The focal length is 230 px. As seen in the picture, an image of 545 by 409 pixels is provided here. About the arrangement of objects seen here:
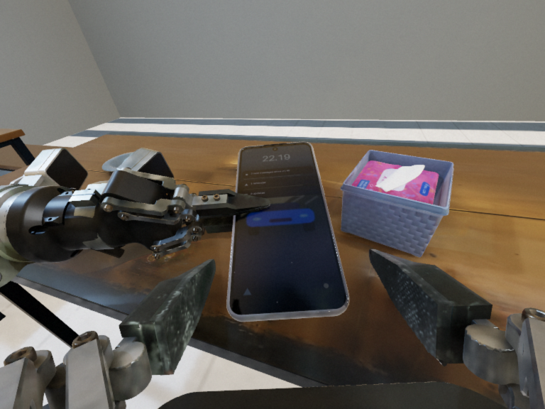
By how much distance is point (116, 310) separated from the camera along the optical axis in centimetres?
28.5

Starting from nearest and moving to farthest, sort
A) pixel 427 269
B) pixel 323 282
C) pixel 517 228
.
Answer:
pixel 427 269
pixel 323 282
pixel 517 228

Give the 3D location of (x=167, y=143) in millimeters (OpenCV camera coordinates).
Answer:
(-356, -205, 777)

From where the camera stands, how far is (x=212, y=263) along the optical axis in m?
0.126

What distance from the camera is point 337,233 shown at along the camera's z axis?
36.2 cm

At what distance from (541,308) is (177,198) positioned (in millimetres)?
386

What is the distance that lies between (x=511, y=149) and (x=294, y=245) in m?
0.680

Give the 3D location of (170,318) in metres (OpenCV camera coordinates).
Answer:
(-0.034, 0.038, 0.076)

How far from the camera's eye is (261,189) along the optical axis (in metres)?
0.212

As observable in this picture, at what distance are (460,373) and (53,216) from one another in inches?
14.61

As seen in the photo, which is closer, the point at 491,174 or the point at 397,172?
the point at 397,172

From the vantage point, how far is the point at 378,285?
0.929ft

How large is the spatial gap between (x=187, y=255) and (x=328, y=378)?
0.794 ft

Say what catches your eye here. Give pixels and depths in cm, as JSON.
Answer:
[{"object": "grey-blue tissue box", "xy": [416, 233], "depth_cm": 29.5}, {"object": "black smartphone", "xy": [285, 243], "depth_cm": 17.5}]

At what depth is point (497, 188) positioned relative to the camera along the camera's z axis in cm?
42.4

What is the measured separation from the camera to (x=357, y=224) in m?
0.340

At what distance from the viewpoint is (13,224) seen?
175 mm

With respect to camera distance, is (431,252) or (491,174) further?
(491,174)
